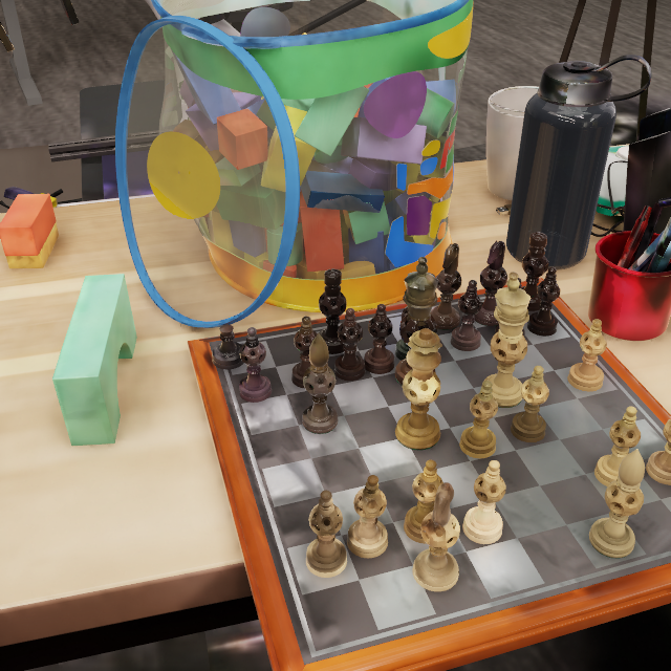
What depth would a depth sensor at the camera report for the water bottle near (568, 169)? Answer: 81 cm
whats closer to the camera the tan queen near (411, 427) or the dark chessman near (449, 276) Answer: the tan queen
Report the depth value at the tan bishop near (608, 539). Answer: 56 cm
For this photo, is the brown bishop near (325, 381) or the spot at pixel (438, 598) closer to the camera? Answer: the spot at pixel (438, 598)
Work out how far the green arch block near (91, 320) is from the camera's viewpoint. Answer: 69 cm
